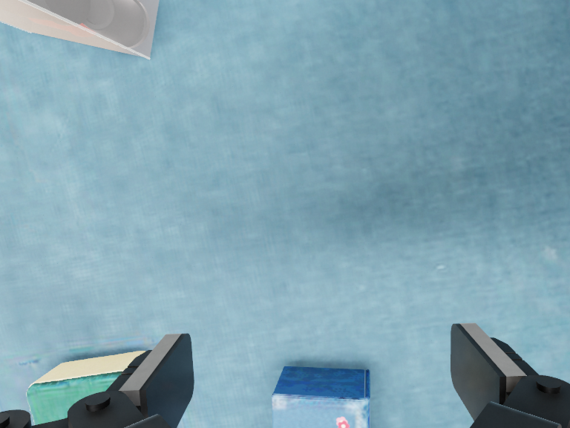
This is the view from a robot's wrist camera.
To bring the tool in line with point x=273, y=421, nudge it left.
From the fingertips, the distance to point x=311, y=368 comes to 0.129 m.
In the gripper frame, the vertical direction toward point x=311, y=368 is down.
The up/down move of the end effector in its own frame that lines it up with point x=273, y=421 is 0.080 m down.
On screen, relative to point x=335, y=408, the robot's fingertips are higher.
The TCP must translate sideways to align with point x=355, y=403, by 0.020 m to the right.
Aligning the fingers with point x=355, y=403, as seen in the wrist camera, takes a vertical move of 0.066 m down.
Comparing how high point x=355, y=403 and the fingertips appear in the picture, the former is lower.
